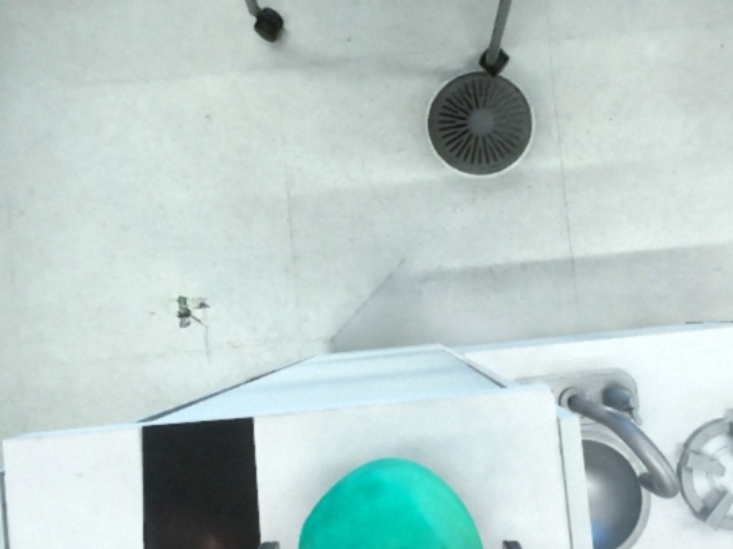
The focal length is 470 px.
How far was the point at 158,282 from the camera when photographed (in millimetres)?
1067

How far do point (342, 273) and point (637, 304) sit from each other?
646mm

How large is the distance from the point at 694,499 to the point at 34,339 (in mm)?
1245

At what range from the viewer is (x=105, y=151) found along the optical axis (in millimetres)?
1105

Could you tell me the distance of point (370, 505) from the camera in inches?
5.87

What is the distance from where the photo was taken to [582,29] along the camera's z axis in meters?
1.047

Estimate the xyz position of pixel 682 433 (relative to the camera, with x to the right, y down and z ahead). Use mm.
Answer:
(387, 195, 531)

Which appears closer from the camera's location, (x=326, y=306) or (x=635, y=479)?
(x=635, y=479)

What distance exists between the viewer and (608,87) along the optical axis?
102.9 centimetres

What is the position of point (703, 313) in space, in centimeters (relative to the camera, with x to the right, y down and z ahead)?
(73.7, 8.6, 96.1)

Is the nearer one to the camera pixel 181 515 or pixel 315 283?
pixel 181 515

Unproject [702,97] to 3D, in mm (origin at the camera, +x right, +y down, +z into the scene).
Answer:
(744, -387, 1009)

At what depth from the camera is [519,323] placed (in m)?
0.993

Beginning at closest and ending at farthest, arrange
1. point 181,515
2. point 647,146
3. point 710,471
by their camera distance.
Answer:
point 181,515 → point 710,471 → point 647,146

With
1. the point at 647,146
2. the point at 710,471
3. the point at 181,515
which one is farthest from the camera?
the point at 647,146

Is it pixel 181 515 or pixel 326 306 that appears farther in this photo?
pixel 326 306

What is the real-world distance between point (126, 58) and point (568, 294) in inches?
43.27

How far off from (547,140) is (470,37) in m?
0.286

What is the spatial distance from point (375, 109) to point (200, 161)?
40.0cm

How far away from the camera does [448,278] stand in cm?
101.5

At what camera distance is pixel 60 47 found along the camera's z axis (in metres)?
1.137

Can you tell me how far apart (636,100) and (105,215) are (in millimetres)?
1188

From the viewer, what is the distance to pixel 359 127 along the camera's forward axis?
3.494ft
